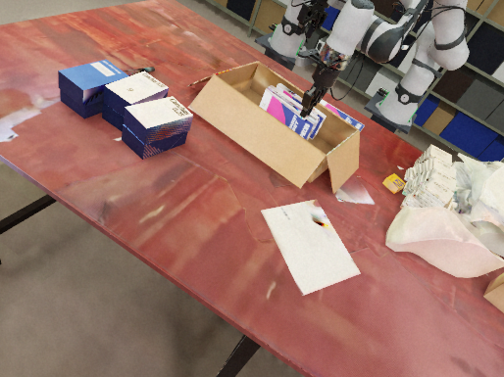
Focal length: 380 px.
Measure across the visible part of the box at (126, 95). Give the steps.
Real size ≈ 16.8 cm
Edge pixels: (107, 104), (158, 80)
Apparent size = √((158 − 107)² + (104 − 80)²) = 56 px
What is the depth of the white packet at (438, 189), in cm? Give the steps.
Real size ≈ 8.9 cm
Edge pixels: (427, 182), (450, 198)
Apparent size = √((450 − 427)² + (198 − 182)²) = 28 px
Depth = focal length × real size / apparent size = 380 × 8.9 / 28 = 120.8 cm
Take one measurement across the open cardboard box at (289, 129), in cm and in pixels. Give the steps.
Real size ≈ 56.5 cm
Edge pixels: (212, 74), (351, 175)
Apparent size = √((351 − 212)² + (175 − 74)²) = 172 px
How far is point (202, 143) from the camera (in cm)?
115.6
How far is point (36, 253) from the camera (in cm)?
181.1
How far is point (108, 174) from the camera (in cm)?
94.9
